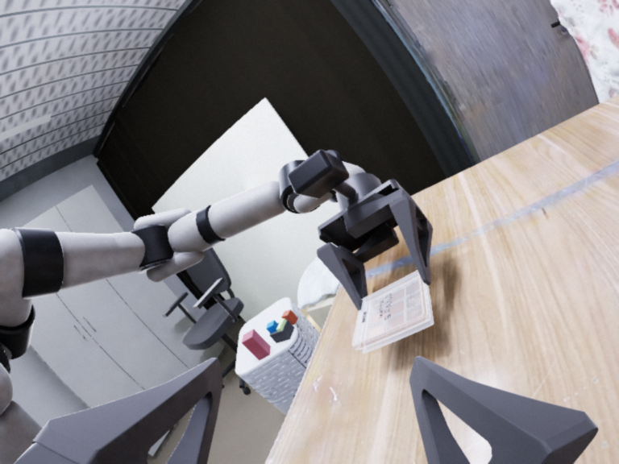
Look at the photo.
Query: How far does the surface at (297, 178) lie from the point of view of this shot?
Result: 25.5cm
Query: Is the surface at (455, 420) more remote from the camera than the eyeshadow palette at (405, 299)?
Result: no
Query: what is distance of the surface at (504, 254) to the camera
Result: 25.7cm
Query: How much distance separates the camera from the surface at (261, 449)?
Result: 123.8cm
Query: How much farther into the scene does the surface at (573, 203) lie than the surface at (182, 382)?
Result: 15.3cm
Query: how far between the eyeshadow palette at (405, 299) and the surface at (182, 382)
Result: 19.7cm
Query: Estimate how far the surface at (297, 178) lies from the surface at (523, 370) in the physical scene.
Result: 23.9cm
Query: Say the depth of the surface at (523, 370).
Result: 15.1cm
